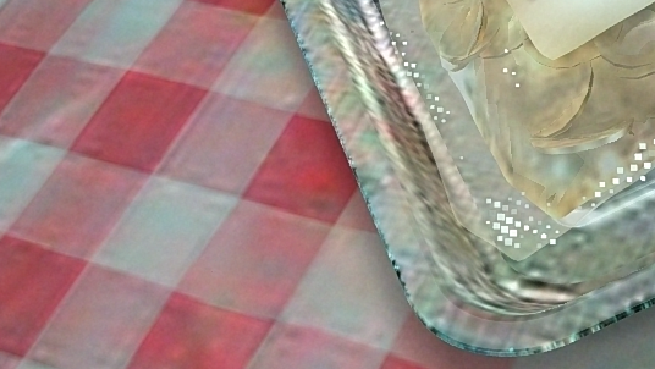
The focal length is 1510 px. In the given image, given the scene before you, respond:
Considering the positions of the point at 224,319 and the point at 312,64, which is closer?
the point at 224,319

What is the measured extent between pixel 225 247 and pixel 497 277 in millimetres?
74

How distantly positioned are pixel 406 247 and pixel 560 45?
58 mm

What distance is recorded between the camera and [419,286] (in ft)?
1.080

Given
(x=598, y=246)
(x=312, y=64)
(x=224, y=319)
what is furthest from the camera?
(x=312, y=64)

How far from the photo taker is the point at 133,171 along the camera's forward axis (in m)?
0.410

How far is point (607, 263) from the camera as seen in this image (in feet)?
1.103

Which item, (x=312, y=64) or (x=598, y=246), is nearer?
(x=598, y=246)

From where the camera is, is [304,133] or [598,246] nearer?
[598,246]

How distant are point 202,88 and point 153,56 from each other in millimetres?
25

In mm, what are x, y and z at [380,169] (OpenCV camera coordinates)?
(13, -4, 356)

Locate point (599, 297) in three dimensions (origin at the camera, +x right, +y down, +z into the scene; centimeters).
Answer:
(5.6, 2.4, 31.1)

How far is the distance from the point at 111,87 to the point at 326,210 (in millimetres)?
92

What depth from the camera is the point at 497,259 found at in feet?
1.139

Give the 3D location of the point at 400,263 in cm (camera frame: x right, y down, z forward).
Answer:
(1.6, 1.8, 33.5)

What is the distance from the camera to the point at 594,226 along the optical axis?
1.129ft

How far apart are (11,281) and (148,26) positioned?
0.093 metres

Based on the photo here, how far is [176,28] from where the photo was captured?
0.444m

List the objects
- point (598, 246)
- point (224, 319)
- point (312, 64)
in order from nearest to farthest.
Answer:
point (598, 246), point (224, 319), point (312, 64)

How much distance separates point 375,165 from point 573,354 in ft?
0.219

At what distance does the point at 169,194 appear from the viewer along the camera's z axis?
1.310 feet

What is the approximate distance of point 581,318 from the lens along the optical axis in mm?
310

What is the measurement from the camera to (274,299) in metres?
0.364
